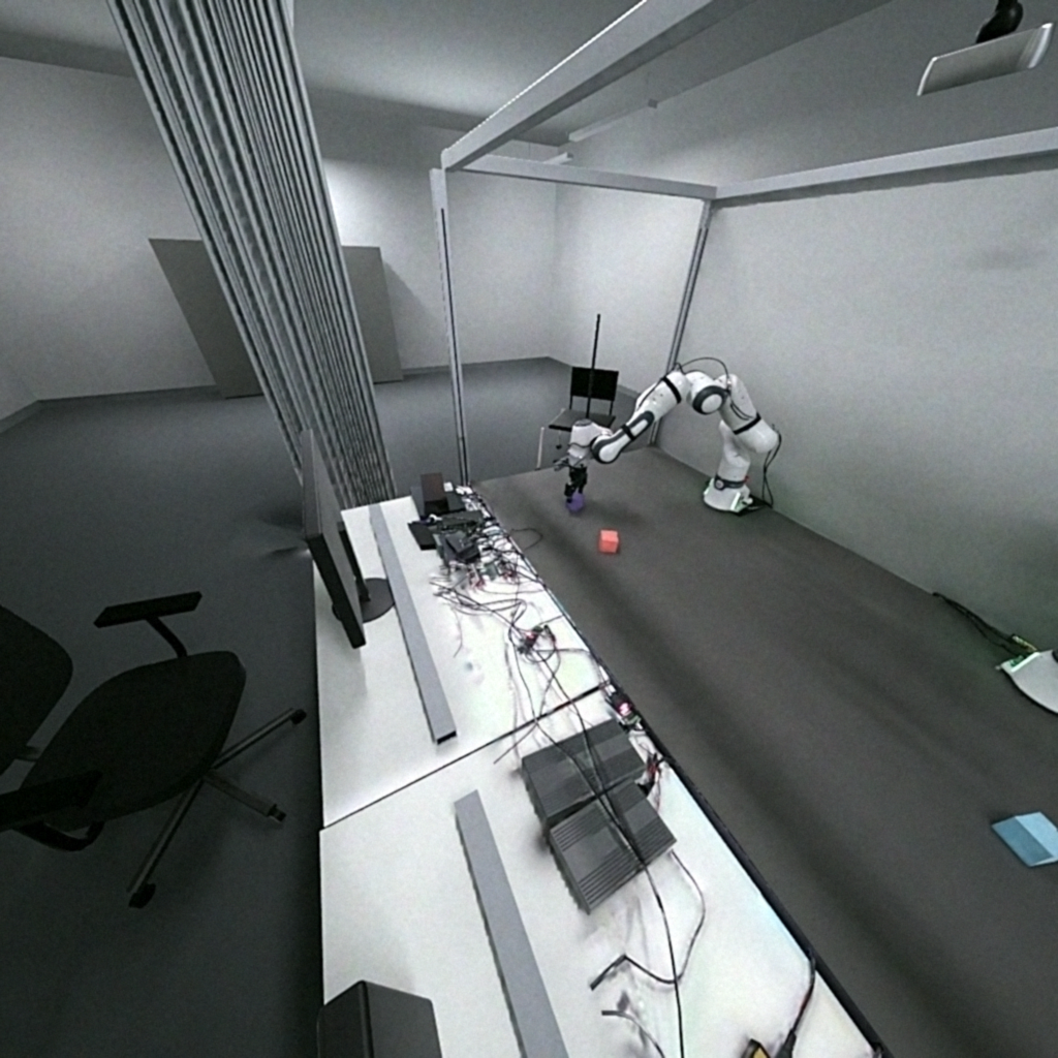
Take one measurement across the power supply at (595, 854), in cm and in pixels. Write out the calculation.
Real size ≈ 11.6 cm
Opposite edges: (567, 874), (622, 836)
Size in the image = sqrt((622 - 567)^2 + (874 - 836)^2) = 67 px
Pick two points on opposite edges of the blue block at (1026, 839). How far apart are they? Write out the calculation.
Real size ≈ 8.6 cm
Opposite edges: (1014, 851), (1048, 820)
Size in the image = sqrt((1048 - 1014)^2 + (851 - 820)^2) = 46 px
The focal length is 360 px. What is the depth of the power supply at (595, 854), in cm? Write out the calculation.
Depth = focal length * real size / size in the image = 360 * 11.6 / 67 = 62.3 cm
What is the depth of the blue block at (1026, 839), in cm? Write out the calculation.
Depth = focal length * real size / size in the image = 360 * 8.6 / 46 = 67.3 cm
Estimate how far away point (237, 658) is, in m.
1.30
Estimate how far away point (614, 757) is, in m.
0.77
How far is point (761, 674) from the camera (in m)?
0.99
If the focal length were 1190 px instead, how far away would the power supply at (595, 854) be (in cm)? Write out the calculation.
Depth = focal length * real size / size in the image = 1190 * 11.6 / 67 = 206.0 cm
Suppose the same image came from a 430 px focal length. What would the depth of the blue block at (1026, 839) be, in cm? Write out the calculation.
Depth = focal length * real size / size in the image = 430 * 8.6 / 46 = 80.4 cm
